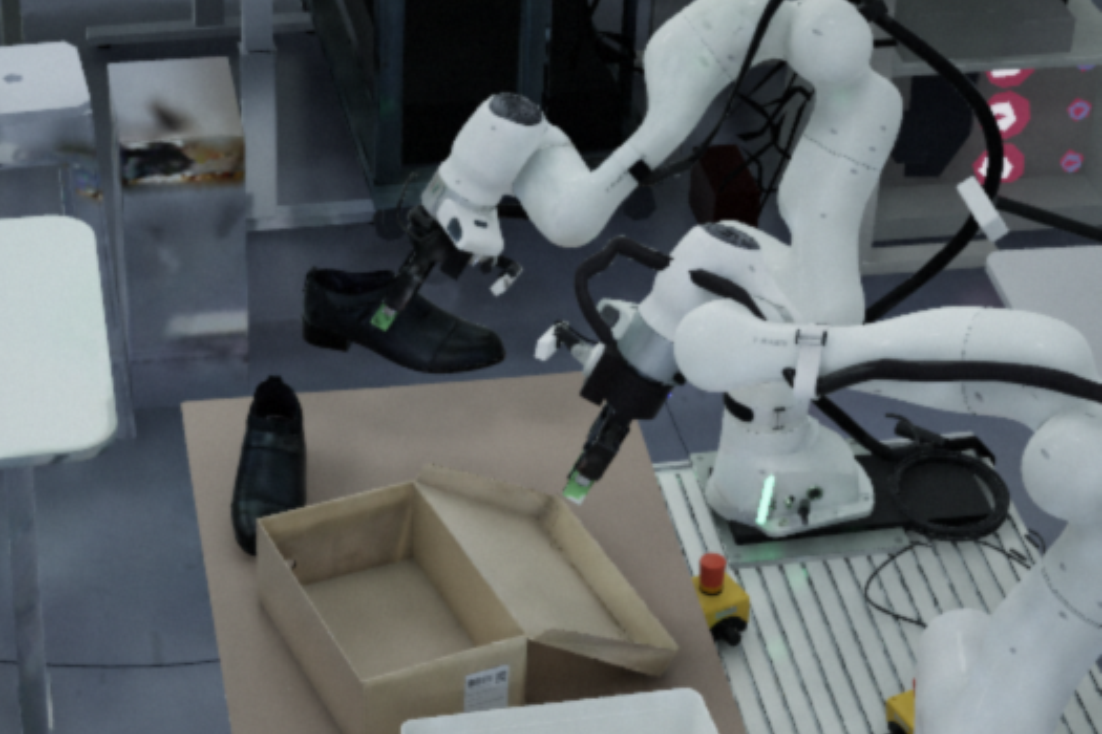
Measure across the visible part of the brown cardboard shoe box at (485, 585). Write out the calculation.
Physical size ≈ 42.2 cm
Edges: (287, 642), (604, 552)
Size in the image = √((604 − 287)² + (642 − 552)²) = 330 px
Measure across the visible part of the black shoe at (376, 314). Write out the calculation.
Physical size ≈ 27.0 cm
Edges: (302, 296), (503, 345)
Size in the image = √((503 − 302)² + (345 − 296)²) = 207 px
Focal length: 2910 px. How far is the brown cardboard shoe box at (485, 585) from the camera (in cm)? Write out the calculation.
Depth = focal length × physical size ÷ size in the image = 2910 × 42.2 ÷ 330 = 372.1 cm
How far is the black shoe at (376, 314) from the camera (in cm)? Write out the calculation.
Depth = focal length × physical size ÷ size in the image = 2910 × 27.0 ÷ 207 = 379.6 cm
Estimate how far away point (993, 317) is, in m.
2.945
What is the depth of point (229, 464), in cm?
380.3
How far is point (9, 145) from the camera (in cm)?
500.4
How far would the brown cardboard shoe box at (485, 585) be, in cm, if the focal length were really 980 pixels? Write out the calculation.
Depth = focal length × physical size ÷ size in the image = 980 × 42.2 ÷ 330 = 125.3 cm
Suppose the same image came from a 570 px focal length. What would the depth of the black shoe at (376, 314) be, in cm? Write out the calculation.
Depth = focal length × physical size ÷ size in the image = 570 × 27.0 ÷ 207 = 74.3 cm
